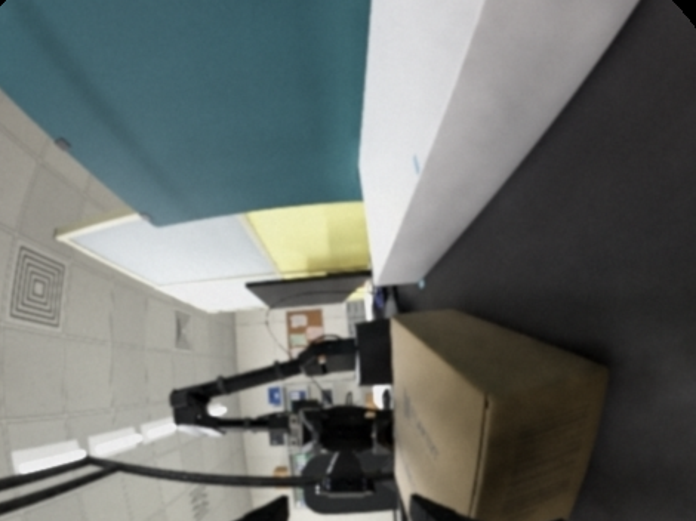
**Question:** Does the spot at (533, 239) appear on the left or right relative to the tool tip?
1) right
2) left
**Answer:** 1

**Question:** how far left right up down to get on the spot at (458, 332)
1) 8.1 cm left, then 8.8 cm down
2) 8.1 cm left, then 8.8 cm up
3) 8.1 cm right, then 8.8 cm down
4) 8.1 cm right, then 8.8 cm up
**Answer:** 4

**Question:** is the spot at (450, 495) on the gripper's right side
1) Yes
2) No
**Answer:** 1

